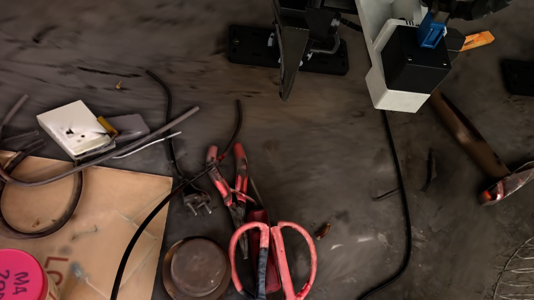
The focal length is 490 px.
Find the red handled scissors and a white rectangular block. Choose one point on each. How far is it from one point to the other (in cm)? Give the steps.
Red handled scissors: pixel (287, 294), depth ≈ 60.1 cm
White rectangular block: pixel (80, 140), depth ≈ 64.0 cm
Offset across the image ≈ 32.8 cm
Depth offset = 64.0 - 60.1 = 3.9 cm
Total distance = sqrt(offset across the image^2 + depth offset^2) = sqrt(32.8^2 + 3.9^2) = 33.0 cm
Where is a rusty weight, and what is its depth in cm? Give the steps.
Location: (208, 262)
Opposite edges: (161, 267), (231, 267)
Span in pixels = 231 - 161 = 70 px
Physical span ≈ 8.2 cm
Distance from the camera = focal length * physical span / span in pixels = 490 * 8.2 / 70 = 57.4 cm
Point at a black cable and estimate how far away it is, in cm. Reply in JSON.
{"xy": [395, 156], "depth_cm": 75.8}
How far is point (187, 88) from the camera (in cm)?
73.8
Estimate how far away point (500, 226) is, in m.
0.750
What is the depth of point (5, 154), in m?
0.631
